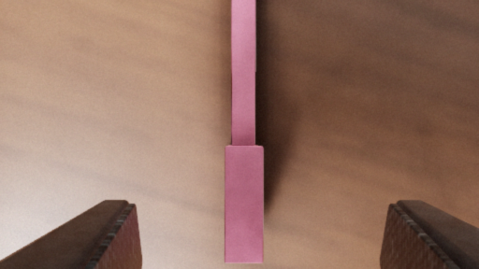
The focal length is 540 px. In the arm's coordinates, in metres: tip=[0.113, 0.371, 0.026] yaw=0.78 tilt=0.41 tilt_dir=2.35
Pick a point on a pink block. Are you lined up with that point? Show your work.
Pink block: pixel (245, 233)
Going straight down, the gripper lands at: (258, 210)
Error right in the image ≈ -0.003 m
Error up in the image ≈ -0.004 m
Image right, in the arm's axes = (cos(yaw), sin(yaw)) = (cos(0.78), sin(0.78)) = (0.711, 0.703)
Image up, in the arm's axes = (-sin(yaw), cos(yaw)) = (-0.703, 0.711)
Move = error right * image right + error up * image up = -0.003 * (0.711, 0.703) + (-0.004) * (-0.703, 0.711) = (0.001, -0.005) m
New position = tip + move = (0.113, 0.371) + (0.001, -0.005) = (0.114, 0.366) m
Distance to move = sqrt(0.001^2 + (-0.005)^2) = 0.005 m
Lined up (within 0.02 m)? 0.005 < 0.02, so yes
